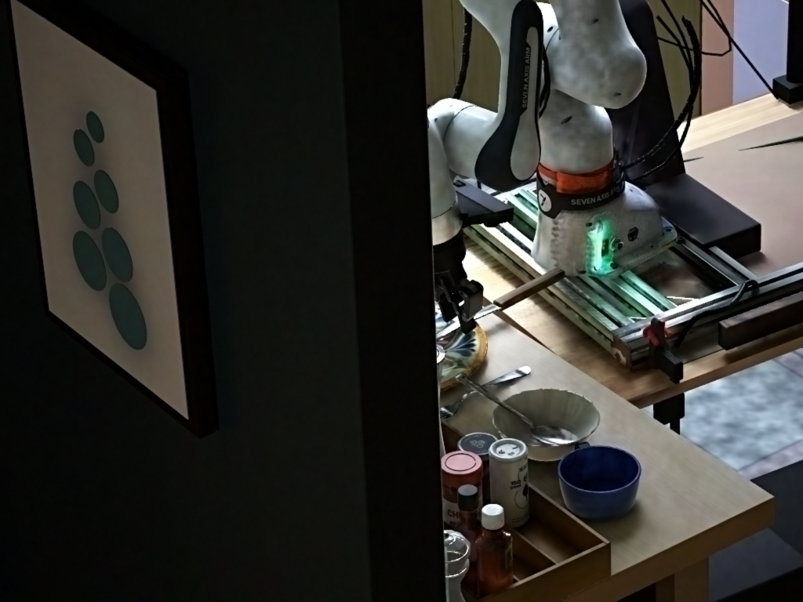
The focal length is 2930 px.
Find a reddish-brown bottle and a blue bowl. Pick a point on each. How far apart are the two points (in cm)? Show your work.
Reddish-brown bottle: pixel (500, 541), depth ≈ 357.0 cm
Blue bowl: pixel (598, 476), depth ≈ 386.8 cm
Gap in the image plane ≈ 15.2 cm
Depth gap = 386.8 - 357.0 = 29.8 cm
Total distance = √(gap in the image plane² + depth gap²) = √(15.2² + 29.8²) = 33.5 cm
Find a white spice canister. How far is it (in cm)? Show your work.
Pixel: (513, 470)
Opposite edges: (490, 485), (528, 483)
Span in the image = √((528 - 490)² + (485 - 483)²) = 38 px
Physical span ≈ 4.9 cm
Depth = focal length × physical span / span in the image = 2930 × 4.9 / 38 = 377.8 cm
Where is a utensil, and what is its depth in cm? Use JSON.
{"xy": [525, 289], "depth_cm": 424.1}
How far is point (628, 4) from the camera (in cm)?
441.5
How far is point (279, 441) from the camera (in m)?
3.469
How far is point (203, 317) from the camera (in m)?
3.506
